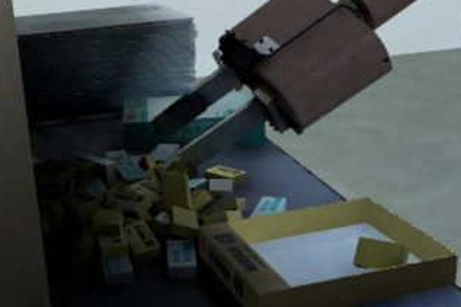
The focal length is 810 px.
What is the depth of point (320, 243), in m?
0.664
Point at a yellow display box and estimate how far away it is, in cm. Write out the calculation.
Position in the image: (285, 272)
Endpoints: (219, 277), (435, 240)
Size in pixels = √((435 − 219)² + (277 − 240)²) = 219 px
True size ≈ 16.5 cm
Depth = focal length × true size / size in pixels = 810 × 16.5 / 219 = 61.0 cm
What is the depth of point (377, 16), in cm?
73.1
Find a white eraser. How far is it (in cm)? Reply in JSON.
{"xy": [133, 172], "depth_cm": 75.5}
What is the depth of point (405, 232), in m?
0.641
